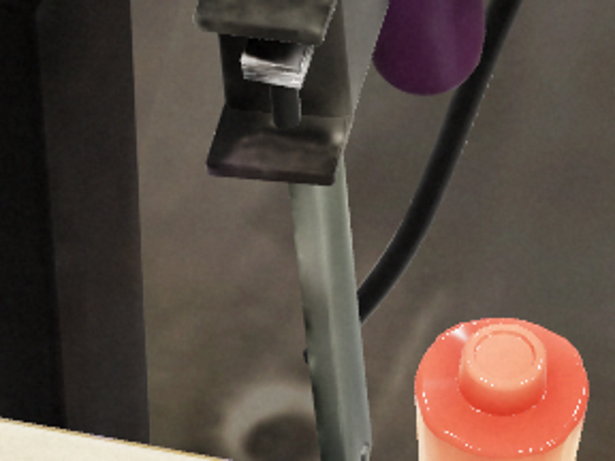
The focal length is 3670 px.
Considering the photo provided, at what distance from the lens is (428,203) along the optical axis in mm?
1061

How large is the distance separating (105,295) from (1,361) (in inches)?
1.29

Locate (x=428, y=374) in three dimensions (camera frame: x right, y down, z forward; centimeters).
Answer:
(1.3, 1.5, 38.8)

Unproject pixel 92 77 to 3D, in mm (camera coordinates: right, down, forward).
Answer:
(-53, -37, 901)

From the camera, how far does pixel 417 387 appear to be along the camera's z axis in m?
0.387

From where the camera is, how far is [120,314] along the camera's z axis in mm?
992

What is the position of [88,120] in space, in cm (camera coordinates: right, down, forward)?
(-5.4, -2.7, 90.9)

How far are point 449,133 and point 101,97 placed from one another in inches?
5.53

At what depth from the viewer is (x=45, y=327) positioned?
0.944m

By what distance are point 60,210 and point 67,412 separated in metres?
0.084

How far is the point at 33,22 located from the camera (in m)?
0.849

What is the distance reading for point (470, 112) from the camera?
1.005m

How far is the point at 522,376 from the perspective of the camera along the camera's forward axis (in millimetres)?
381

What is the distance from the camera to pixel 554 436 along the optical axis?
38.3 cm

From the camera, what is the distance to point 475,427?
383 millimetres

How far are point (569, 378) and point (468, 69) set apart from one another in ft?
1.242
